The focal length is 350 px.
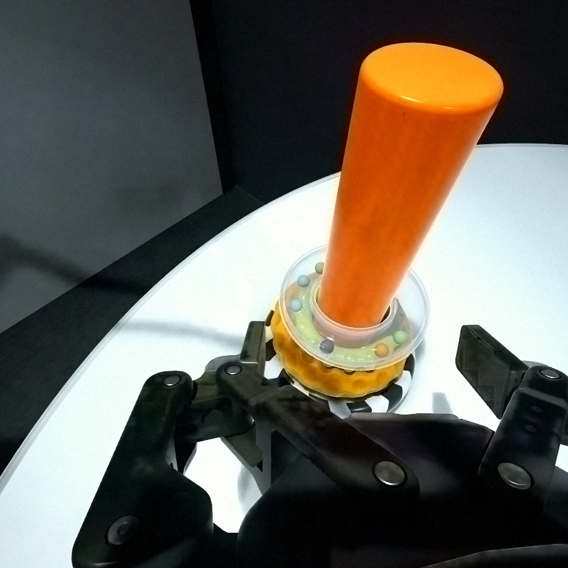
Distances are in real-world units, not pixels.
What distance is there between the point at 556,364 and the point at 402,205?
222 mm

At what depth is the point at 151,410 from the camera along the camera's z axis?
0.309 ft

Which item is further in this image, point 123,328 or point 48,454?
point 123,328

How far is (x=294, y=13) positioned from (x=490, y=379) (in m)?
1.377

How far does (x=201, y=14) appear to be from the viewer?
4.483 ft

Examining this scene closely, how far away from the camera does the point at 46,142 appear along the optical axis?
1.221 meters

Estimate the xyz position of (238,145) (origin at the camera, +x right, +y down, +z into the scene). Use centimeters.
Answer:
(-23.3, -71.3, 180.6)

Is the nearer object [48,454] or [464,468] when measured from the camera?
[464,468]

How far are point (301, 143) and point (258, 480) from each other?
5.018 ft

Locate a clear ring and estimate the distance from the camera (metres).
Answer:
[352,343], 0.170 metres

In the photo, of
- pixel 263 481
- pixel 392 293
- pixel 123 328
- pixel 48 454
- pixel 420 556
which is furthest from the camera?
pixel 123 328

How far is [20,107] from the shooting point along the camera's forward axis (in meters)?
1.115

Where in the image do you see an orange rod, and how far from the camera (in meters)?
(428, 135), 0.095 meters

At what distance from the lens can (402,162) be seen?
103 millimetres

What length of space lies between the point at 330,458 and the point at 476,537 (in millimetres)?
29

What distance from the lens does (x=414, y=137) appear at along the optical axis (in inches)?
3.79

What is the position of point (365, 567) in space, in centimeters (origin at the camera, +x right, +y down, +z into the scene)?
(1.4, 4.9, 6.1)

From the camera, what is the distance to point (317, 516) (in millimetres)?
69

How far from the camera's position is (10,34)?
39.59 inches
